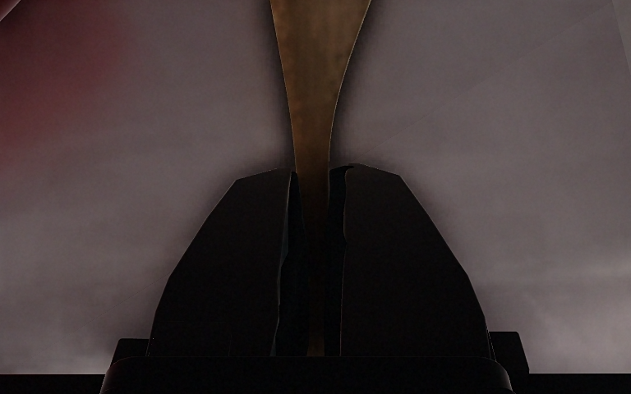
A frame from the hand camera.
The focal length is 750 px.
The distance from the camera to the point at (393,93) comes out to 0.132 m.
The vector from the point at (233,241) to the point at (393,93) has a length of 0.050 m.
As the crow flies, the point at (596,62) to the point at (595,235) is 0.031 m.
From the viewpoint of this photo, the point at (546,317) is 0.130 m away.
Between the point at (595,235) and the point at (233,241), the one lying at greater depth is the point at (595,235).
